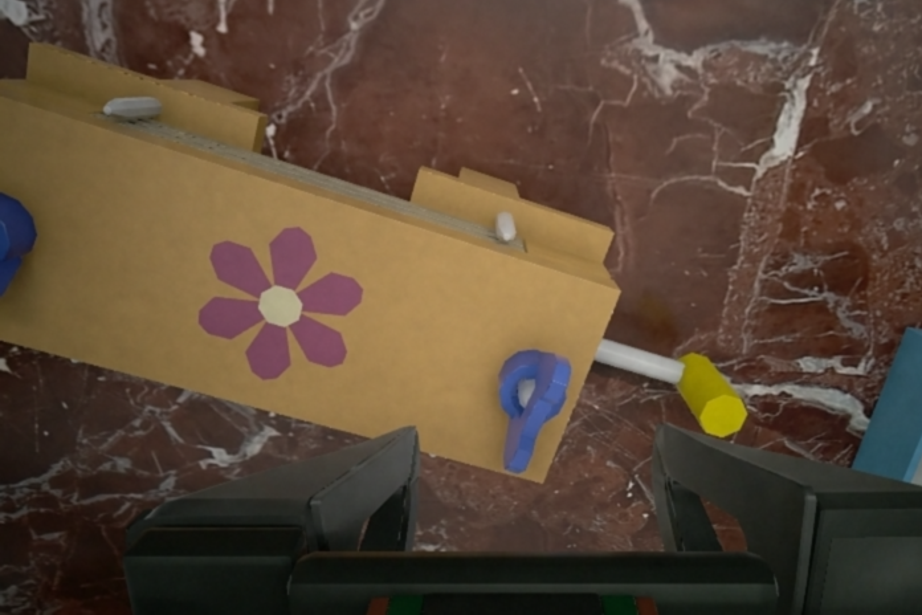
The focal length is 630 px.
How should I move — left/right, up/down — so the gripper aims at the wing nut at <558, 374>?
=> 0.3 inches to the right, then 0.3 inches up.
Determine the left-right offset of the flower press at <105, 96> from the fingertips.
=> 5.5 inches to the left.
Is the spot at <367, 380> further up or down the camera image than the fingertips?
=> Up.
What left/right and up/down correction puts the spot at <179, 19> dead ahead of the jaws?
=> 5.3 inches to the left, then 4.5 inches up.
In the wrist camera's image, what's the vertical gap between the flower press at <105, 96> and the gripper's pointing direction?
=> 3.3 inches up.
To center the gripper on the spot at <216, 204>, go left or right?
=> Left.
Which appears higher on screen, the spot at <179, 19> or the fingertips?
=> The spot at <179, 19>.
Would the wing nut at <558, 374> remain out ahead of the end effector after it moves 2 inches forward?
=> No.
